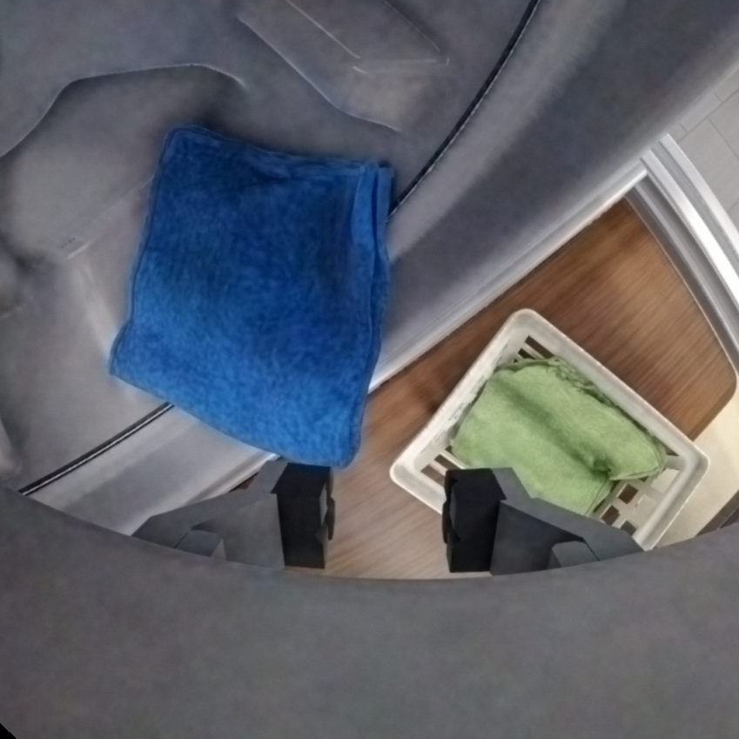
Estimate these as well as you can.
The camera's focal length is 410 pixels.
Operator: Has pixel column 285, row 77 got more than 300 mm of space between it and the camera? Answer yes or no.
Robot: No
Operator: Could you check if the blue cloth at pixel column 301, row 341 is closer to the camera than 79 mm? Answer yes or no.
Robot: No
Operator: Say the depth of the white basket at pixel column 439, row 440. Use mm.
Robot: ~228 mm
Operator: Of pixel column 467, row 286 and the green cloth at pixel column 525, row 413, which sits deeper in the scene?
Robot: The green cloth at pixel column 525, row 413
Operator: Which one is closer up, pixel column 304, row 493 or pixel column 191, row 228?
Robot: Pixel column 304, row 493
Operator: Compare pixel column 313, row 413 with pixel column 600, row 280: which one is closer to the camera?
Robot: Pixel column 313, row 413
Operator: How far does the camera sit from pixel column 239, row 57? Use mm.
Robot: ~103 mm
